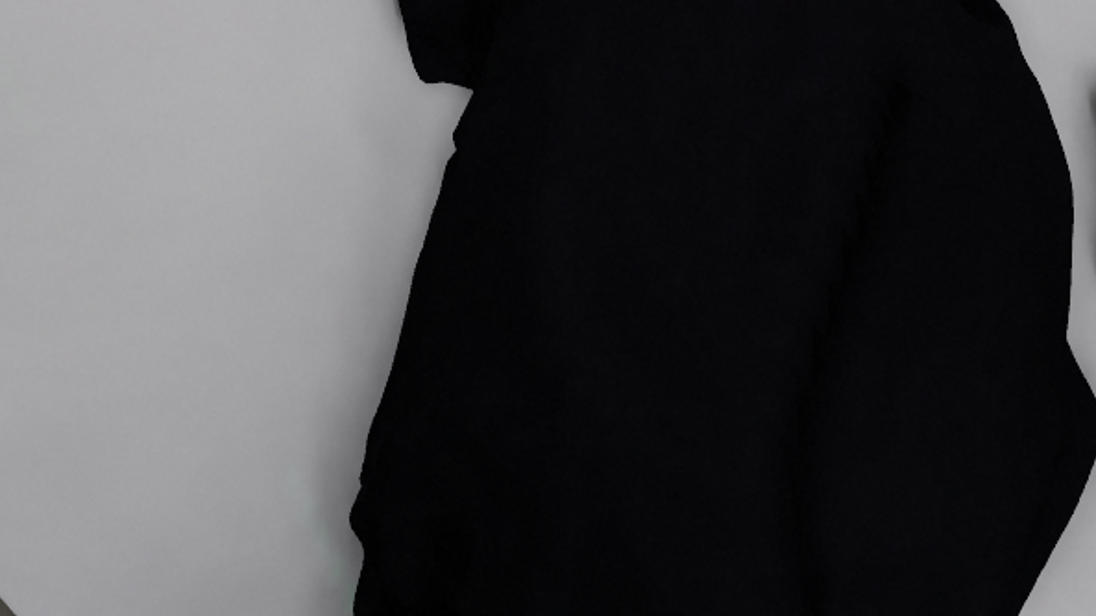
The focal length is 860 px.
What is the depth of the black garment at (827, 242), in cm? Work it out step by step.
Physical span ≈ 19.0 cm
Opposite edges: (423, 245), (1071, 241)
Span in pixels = sqrt((1071 - 423)^2 + (245 - 241)^2) = 648 px
Depth = focal length * physical span / span in pixels = 860 * 19.0 / 648 = 25.2 cm
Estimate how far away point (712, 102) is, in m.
0.247
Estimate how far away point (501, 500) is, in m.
0.246
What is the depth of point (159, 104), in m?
0.315
